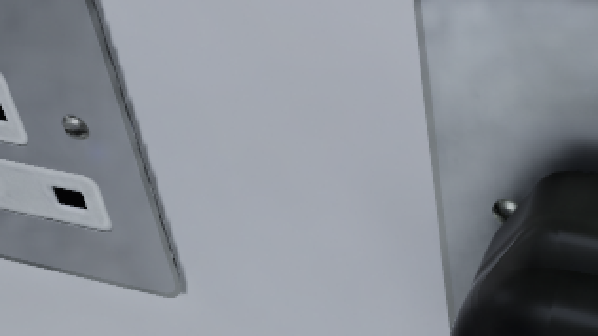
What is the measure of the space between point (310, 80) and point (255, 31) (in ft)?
0.039

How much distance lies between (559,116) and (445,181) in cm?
2.5

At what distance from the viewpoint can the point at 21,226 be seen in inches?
9.97

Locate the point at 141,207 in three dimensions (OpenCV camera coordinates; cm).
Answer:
(-3.1, 0.8, 23.1)

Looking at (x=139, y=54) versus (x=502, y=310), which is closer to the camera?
(x=502, y=310)

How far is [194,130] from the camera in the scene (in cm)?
21.3

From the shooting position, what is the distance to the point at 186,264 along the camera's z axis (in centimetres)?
24.1

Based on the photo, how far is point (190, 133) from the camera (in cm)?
21.4

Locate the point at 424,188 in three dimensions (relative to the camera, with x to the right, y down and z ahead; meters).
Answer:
(0.021, 0.003, 0.198)

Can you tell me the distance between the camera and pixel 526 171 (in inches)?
7.23

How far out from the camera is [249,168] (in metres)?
0.213

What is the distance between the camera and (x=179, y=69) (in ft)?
0.670

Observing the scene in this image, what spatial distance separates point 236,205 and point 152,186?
0.059ft

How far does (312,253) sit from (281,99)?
0.036m

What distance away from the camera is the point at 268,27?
7.46 inches

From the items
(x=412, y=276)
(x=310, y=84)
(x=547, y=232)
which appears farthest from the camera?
(x=412, y=276)

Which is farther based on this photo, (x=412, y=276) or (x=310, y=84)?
(x=412, y=276)
